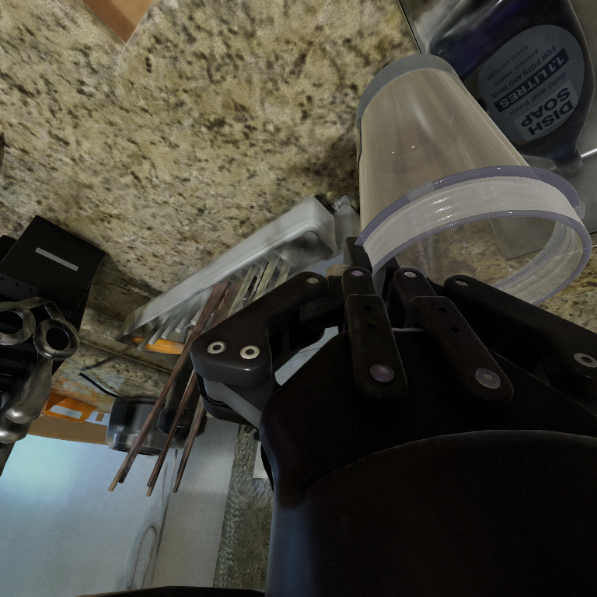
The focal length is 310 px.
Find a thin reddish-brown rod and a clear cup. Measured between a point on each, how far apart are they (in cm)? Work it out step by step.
Thin reddish-brown rod: pixel (181, 361), depth ≈ 35.7 cm
Clear cup: pixel (421, 192), depth ≈ 12.4 cm
Difference across the image ≈ 21.4 cm
Depth difference = 35.7 − 12.4 = 23.3 cm
Distance = √(difference across the image² + depth difference²) = √(21.4² + 23.3²) = 31.6 cm
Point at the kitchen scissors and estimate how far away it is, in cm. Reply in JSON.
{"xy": [57, 319], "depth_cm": 38.7}
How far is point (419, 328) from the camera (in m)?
0.102
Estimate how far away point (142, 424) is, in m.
0.754
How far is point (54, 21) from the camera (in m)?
0.246
